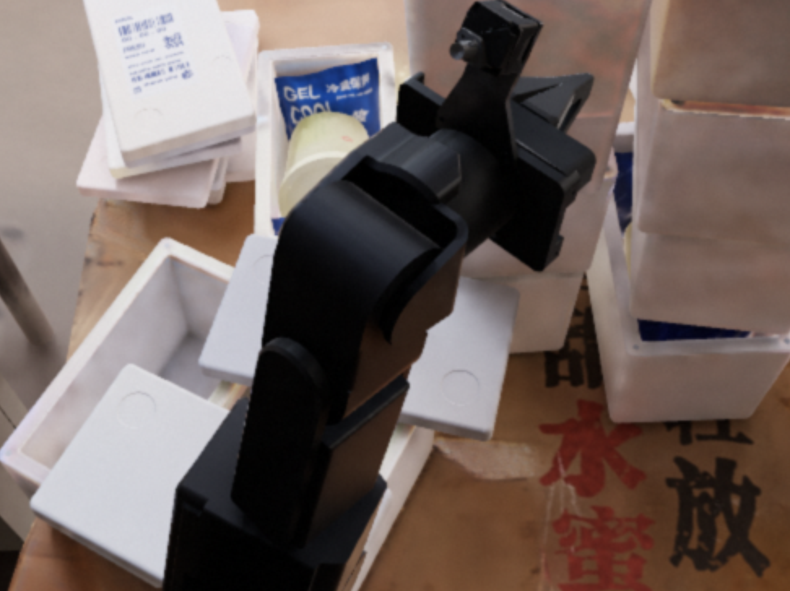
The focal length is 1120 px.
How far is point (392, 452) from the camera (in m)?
0.925
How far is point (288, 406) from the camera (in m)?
0.535
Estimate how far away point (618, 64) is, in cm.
68.1
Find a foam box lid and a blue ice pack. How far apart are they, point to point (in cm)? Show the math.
Foam box lid: at (145, 25), depth: about 125.1 cm
Blue ice pack: at (347, 93), depth: about 121.3 cm
Gap across the image: about 23.8 cm
Depth gap = 125.1 - 121.3 = 3.8 cm
Total distance = sqrt(gap across the image^2 + depth gap^2) = sqrt(23.8^2 + 3.8^2) = 24.1 cm
